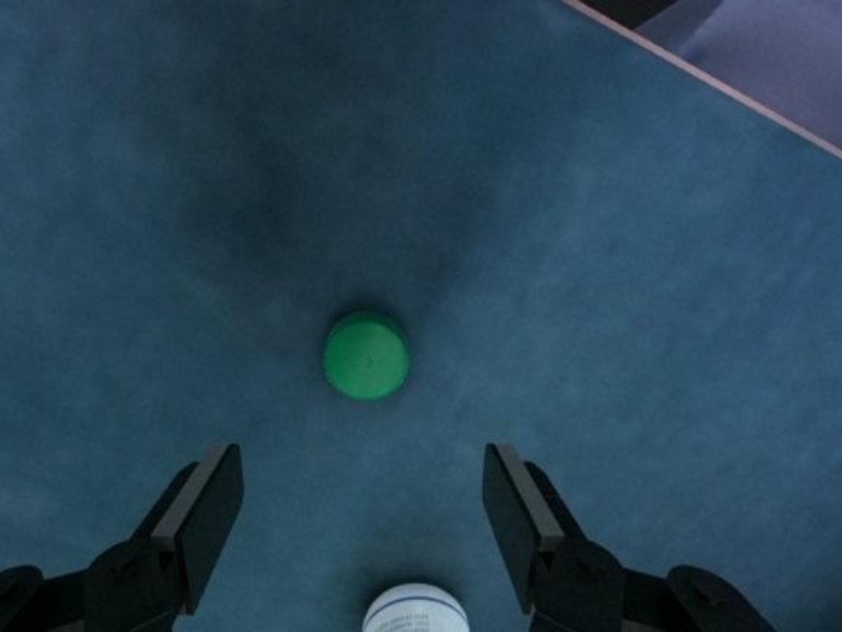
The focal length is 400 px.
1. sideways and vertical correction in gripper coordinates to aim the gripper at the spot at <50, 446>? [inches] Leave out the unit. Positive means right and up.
[-6.9, -2.0]
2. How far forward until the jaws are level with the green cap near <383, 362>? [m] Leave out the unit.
0.070
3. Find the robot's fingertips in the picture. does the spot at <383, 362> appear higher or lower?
Higher.
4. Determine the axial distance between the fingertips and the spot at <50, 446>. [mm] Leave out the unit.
87
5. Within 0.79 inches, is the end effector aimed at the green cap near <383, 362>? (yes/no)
Yes.
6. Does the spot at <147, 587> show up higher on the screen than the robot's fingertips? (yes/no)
No.
